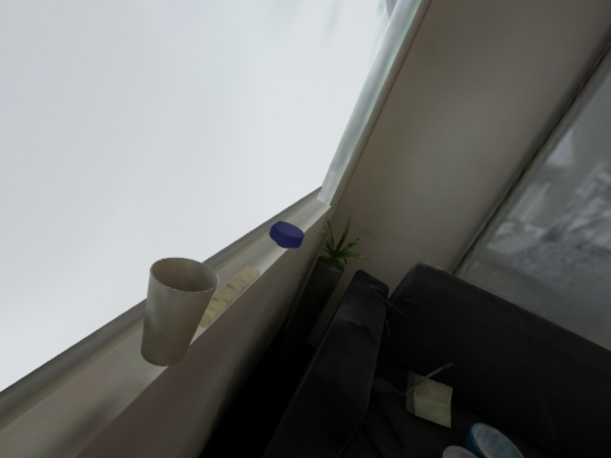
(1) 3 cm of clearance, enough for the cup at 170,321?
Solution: no
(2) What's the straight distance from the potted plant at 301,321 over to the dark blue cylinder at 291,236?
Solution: about 81.4 cm
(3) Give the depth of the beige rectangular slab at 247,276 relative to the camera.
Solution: about 56.6 cm
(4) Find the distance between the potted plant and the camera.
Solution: about 146.9 cm
